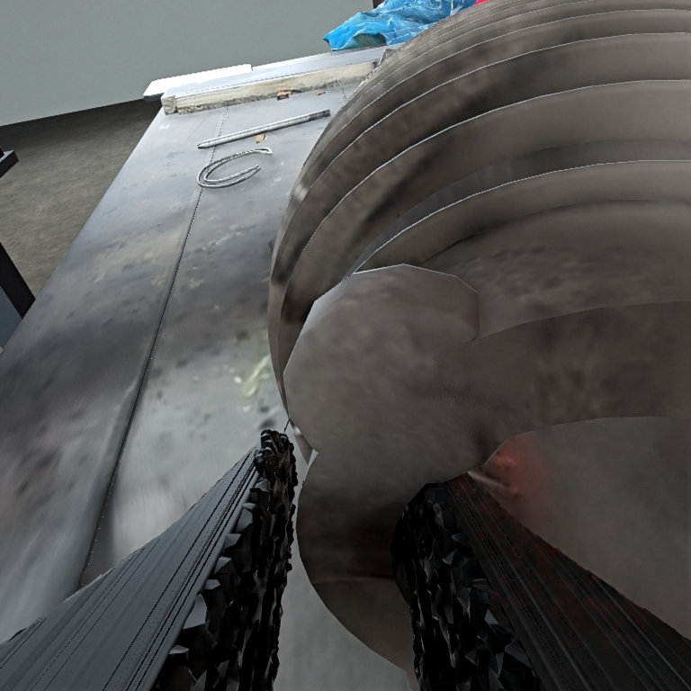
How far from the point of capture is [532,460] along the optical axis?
0.432 feet

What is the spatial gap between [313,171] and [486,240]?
0.143 ft

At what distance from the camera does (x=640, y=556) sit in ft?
0.342

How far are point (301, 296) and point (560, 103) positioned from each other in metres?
0.050

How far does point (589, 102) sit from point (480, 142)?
0.048 feet

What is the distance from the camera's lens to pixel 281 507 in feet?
0.267

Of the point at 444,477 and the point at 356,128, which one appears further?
the point at 356,128

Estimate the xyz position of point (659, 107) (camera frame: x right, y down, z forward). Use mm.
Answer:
(42, -32, 72)

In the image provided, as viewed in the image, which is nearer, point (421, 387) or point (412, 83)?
point (421, 387)

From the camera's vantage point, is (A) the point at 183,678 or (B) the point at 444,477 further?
(B) the point at 444,477

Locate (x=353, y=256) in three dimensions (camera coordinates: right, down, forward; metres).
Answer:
(0.001, -0.015, 0.092)

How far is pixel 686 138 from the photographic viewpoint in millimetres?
73

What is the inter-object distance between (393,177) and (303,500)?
50mm

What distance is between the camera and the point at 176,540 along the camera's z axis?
5.5cm

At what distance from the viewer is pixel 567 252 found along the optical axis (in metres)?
0.062

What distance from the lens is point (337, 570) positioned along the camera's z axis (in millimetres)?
83

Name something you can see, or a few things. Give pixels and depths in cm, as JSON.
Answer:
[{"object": "wooden board", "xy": [268, 76], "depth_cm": 61.3}, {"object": "open metal ring", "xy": [268, 153], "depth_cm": 43.3}, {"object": "metal rod", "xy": [248, 134], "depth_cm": 50.6}]

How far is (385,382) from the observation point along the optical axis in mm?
61
